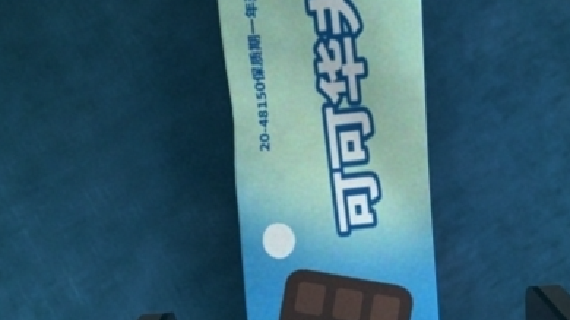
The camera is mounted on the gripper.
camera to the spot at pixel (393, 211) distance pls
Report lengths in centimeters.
17.3 cm.

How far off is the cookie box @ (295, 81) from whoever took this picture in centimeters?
16.9 cm.

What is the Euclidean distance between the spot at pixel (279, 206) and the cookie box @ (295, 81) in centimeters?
3.5 cm.

